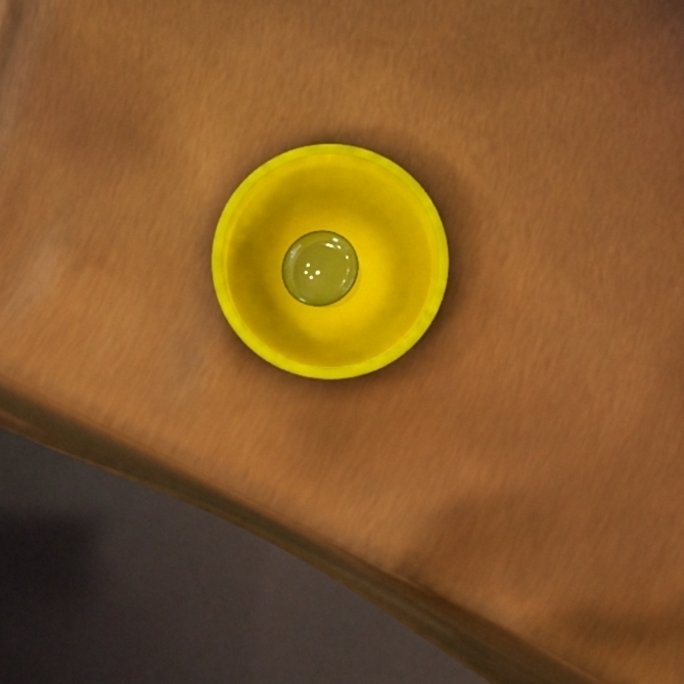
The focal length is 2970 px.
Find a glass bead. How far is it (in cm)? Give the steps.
Location: (312, 269)
Opposite edges: (292, 295), (347, 240)
Span in the image = sqrt((347 - 292)**2 + (295 - 240)**2) = 78 px
Real span ~ 2.1 cm
Depth = focal length * real span / span in the image = 2970 * 2.1 / 78 = 80.0 cm
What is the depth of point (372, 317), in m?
0.778
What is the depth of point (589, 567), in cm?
77.0
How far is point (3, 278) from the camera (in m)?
0.785
